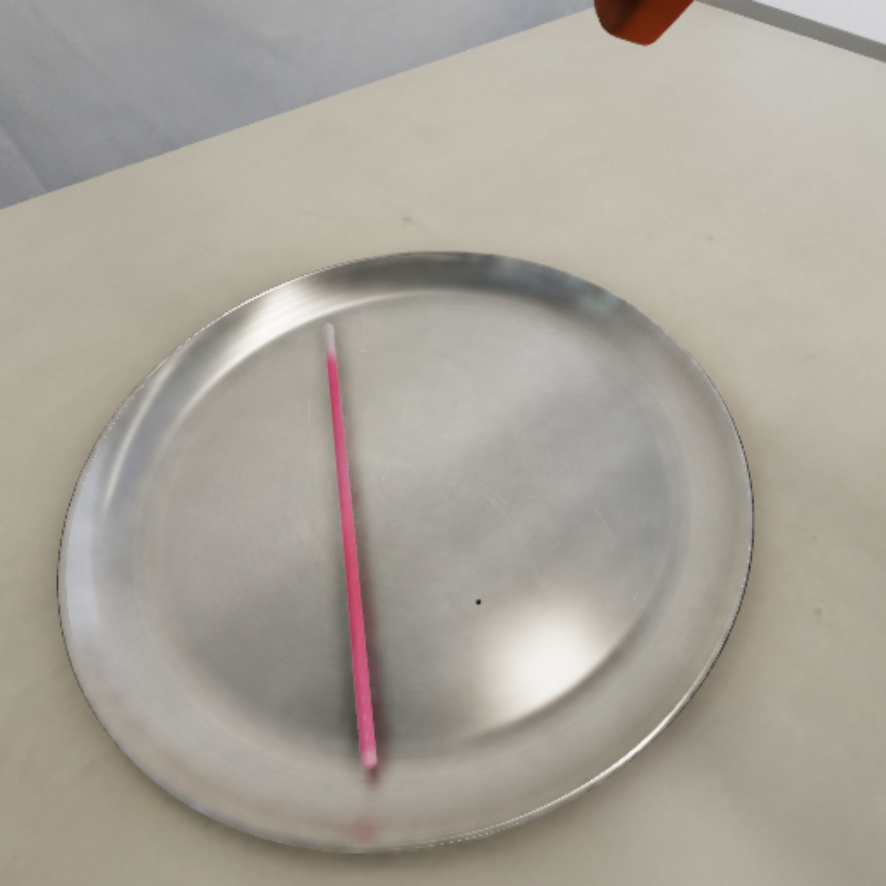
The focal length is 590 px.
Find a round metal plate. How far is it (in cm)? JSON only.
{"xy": [224, 644], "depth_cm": 20.4}
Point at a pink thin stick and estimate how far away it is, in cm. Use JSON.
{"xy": [368, 763], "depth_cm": 17.6}
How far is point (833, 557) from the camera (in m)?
0.227
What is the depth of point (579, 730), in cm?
18.5
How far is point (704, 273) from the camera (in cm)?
33.3
